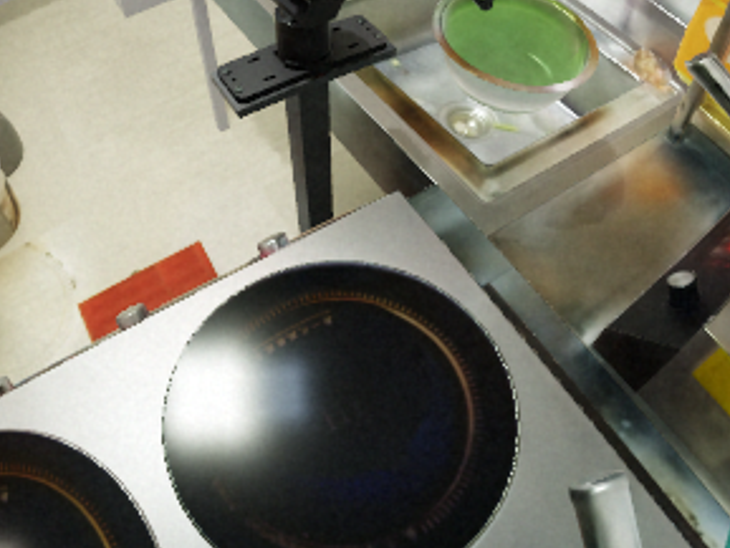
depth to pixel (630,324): 0.588 m
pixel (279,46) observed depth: 0.635 m
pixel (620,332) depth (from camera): 0.586 m
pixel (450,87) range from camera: 1.197 m
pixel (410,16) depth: 1.174 m
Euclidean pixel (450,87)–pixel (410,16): 0.174 m
